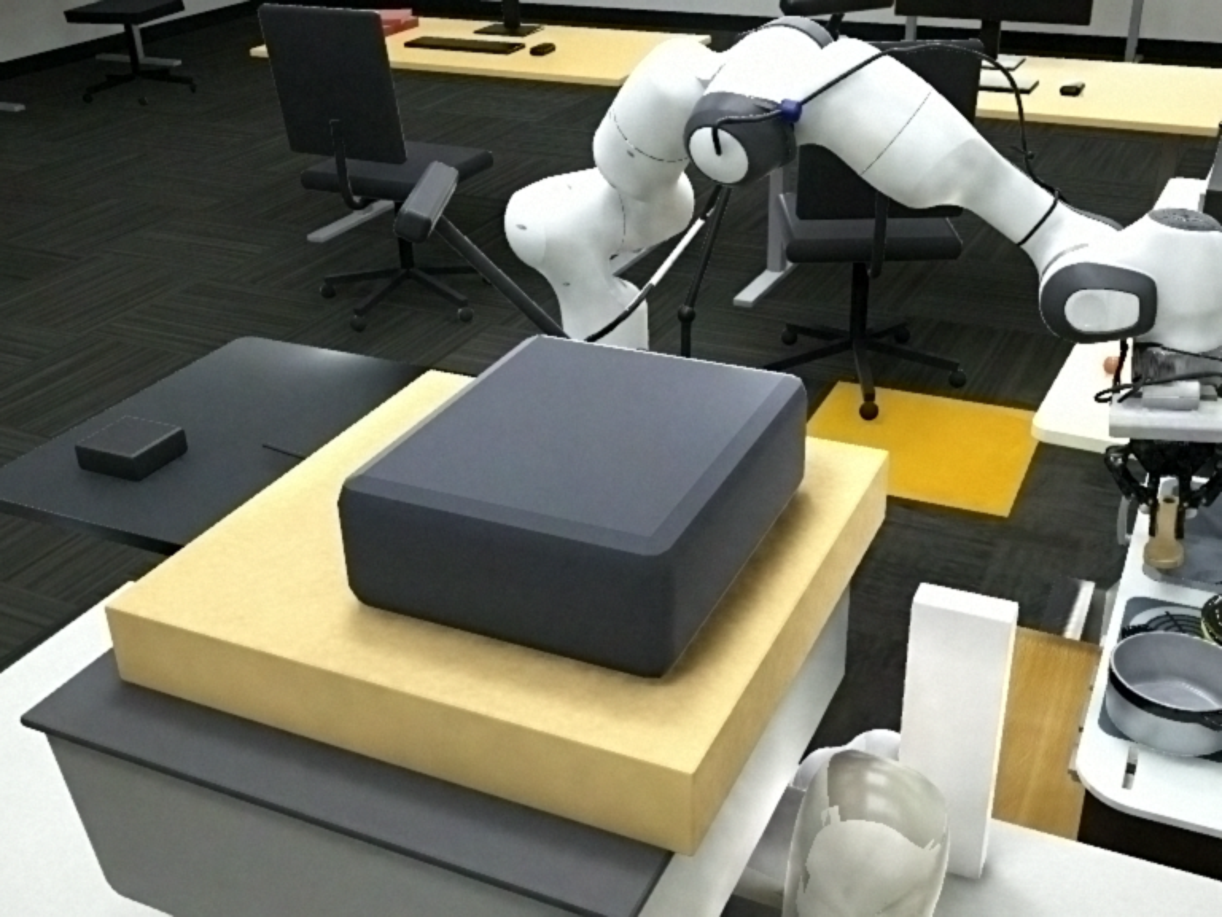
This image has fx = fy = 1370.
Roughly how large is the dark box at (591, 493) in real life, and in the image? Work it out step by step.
Real size: about 18.3 cm
Opposite edges: (393, 441), (762, 538)
Size in pixels = sqrt((762 - 393)^2 + (538 - 441)^2) = 382 px
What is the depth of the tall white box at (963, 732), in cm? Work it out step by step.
Real size: about 5.8 cm
Opposite edges: (900, 724), (1000, 738)
Size in pixels = sqrt((1000 - 900)^2 + (738 - 724)^2) = 101 px
Distance from the camera = focal length * real size / size in pixels = 1370 * 5.8 / 101 = 78.7 cm
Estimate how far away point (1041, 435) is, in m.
2.19
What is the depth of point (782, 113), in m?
1.34
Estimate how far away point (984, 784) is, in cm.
81.7
